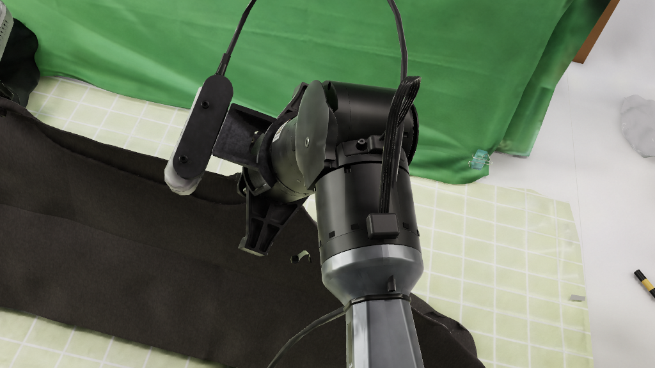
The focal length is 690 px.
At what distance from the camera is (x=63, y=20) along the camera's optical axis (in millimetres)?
1019

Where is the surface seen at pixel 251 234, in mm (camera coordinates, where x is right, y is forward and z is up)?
(-60, 540, -39)

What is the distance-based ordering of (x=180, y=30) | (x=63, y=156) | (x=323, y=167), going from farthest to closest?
(x=180, y=30) > (x=63, y=156) > (x=323, y=167)

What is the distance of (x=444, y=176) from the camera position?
1084 mm

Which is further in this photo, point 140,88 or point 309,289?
point 140,88

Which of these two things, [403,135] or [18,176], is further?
[18,176]

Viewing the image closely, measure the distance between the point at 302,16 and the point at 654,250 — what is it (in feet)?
2.112

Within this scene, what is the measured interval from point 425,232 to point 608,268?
28.1cm

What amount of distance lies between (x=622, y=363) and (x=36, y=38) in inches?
37.58

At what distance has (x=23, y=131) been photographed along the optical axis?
26.60 inches

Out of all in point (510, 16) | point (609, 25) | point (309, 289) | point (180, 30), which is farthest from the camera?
point (609, 25)

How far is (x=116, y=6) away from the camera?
0.989 m

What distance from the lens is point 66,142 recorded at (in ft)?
2.192

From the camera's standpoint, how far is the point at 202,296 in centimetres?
76.9

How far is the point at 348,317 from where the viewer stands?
374mm

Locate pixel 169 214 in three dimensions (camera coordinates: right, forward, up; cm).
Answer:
(-16.0, 69.9, -3.1)

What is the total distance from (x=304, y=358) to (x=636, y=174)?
2.309 feet

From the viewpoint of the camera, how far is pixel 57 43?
1.045 m

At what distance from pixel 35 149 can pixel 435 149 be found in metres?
0.620

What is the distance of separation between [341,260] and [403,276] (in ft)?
0.113

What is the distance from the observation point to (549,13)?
2.960 ft

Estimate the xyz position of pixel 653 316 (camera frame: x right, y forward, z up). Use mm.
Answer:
(464, 986, -189)

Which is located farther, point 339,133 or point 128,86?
point 128,86
